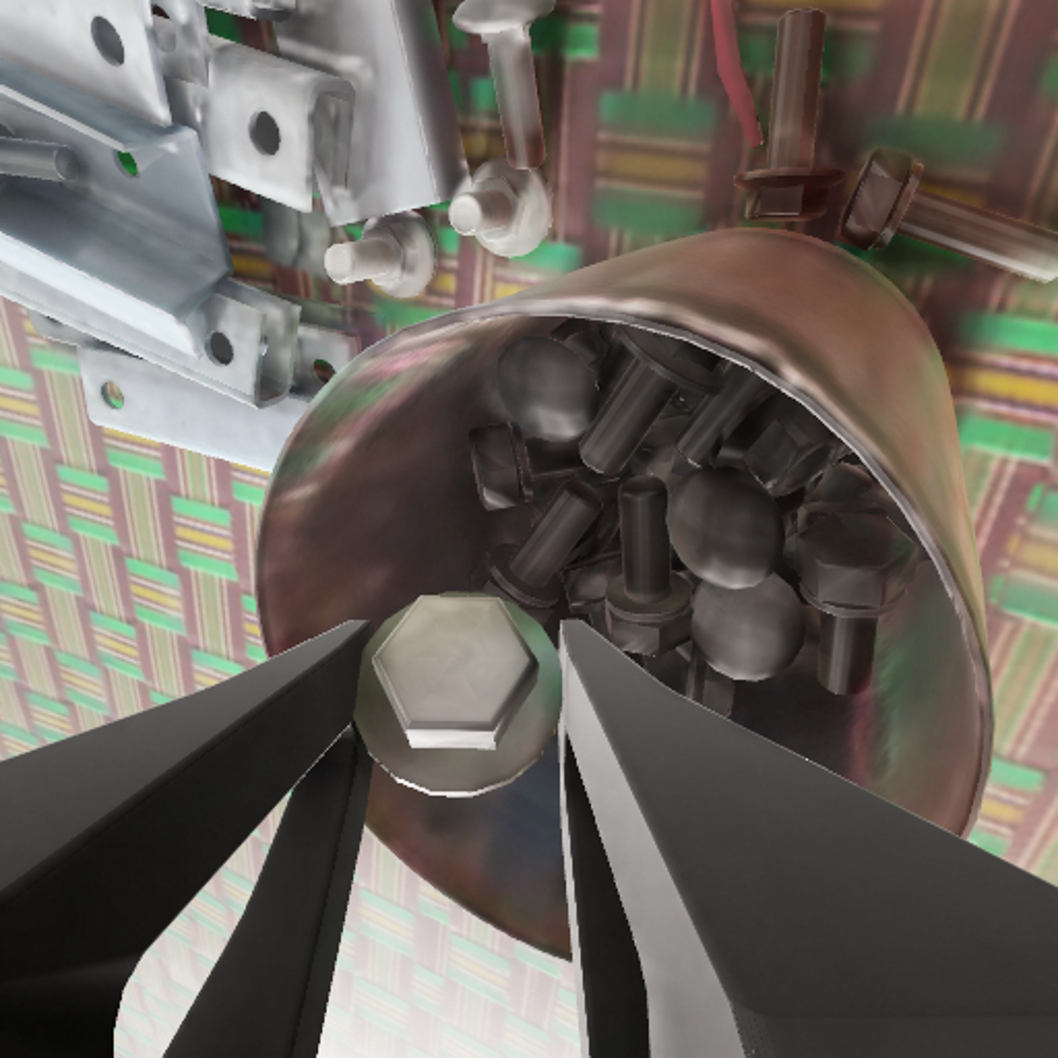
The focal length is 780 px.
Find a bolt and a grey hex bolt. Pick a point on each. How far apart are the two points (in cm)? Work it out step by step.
Bolt: at (747, 635), depth ≈ 16.1 cm
Grey hex bolt: at (428, 713), depth ≈ 8.1 cm
Difference in the image plane ≈ 5.5 cm
Depth difference = 16.1 - 8.1 = 8.0 cm
Total distance = √(difference in the image plane² + depth difference²) = √(5.5² + 8.0²) = 9.7 cm
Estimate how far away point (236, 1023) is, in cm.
7.2
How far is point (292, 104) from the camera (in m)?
0.19
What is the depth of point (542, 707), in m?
0.09
